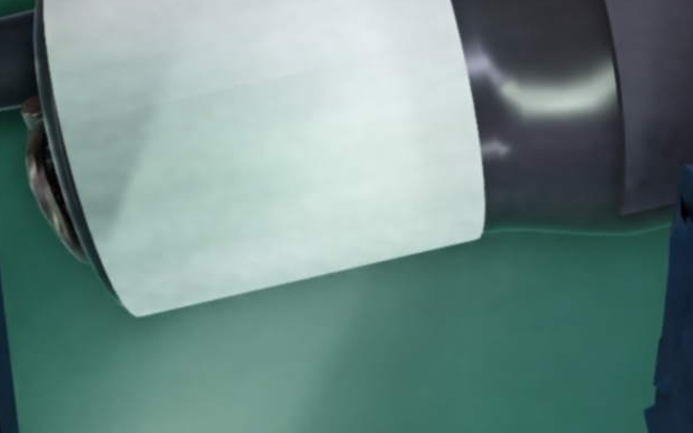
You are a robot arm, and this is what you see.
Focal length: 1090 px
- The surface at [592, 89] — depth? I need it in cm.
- 9.0cm
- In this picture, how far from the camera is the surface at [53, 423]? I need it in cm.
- 14.2cm
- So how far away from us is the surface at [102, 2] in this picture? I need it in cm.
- 9.3cm
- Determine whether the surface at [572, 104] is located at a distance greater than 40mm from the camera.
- yes
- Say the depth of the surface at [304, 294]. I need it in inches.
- 5.5in
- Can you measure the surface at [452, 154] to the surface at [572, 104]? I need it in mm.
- 11mm
